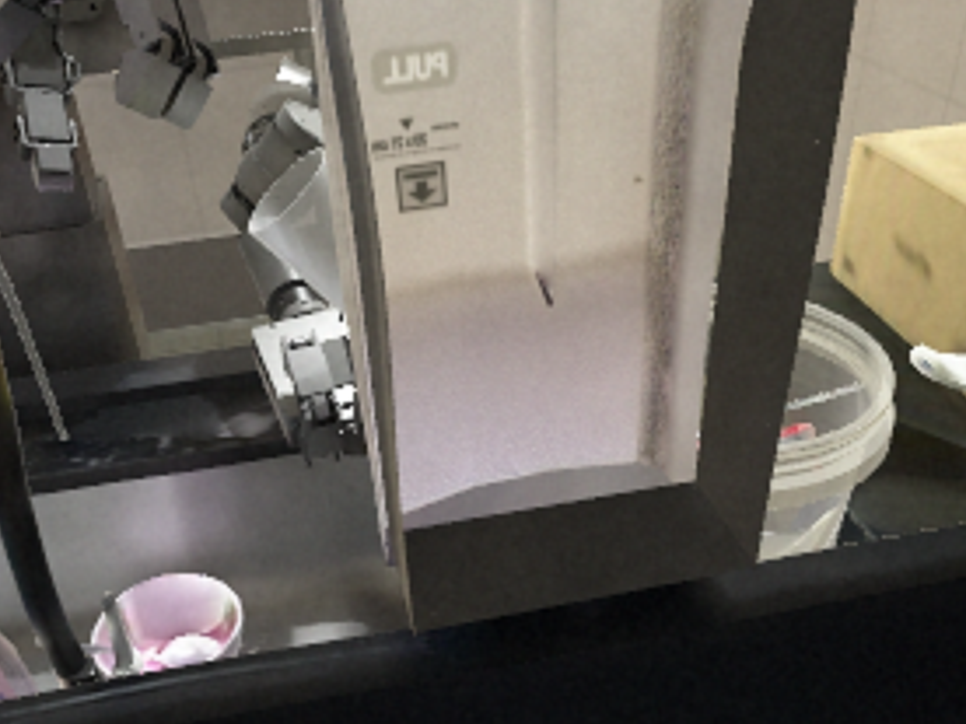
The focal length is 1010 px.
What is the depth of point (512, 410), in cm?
47.1
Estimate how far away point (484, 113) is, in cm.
39.1
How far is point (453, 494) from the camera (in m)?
0.490
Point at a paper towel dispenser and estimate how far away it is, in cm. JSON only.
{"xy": [509, 480], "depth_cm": 49.2}
